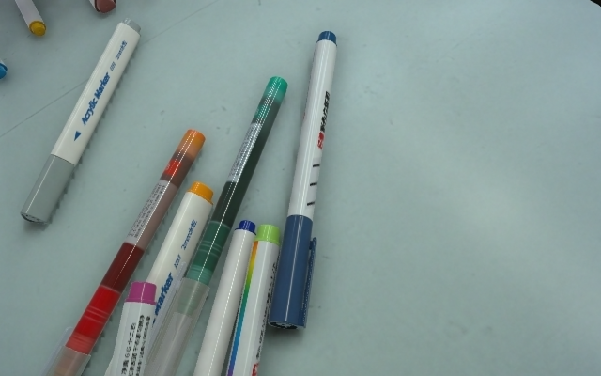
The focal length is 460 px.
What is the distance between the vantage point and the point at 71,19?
28.4cm

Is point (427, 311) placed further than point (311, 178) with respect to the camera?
No

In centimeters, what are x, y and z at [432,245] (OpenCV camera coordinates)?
(5.0, 2.2, 17.1)

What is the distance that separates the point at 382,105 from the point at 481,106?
4.2 cm

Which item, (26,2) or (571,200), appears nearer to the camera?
(571,200)

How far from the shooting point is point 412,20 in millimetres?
229

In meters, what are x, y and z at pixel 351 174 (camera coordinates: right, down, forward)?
(0.022, -0.006, 0.193)

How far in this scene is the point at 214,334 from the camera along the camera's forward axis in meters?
0.16

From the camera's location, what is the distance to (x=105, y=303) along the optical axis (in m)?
0.17

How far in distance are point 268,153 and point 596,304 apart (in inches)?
5.38

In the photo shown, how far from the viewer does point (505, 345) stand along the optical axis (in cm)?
15.0

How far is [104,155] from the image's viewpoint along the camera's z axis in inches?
8.82

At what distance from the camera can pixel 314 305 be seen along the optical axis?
6.64 inches

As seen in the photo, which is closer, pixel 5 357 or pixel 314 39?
pixel 5 357

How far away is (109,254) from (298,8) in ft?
0.52

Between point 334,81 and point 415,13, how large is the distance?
0.187ft

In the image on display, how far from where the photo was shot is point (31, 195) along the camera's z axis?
0.20 meters
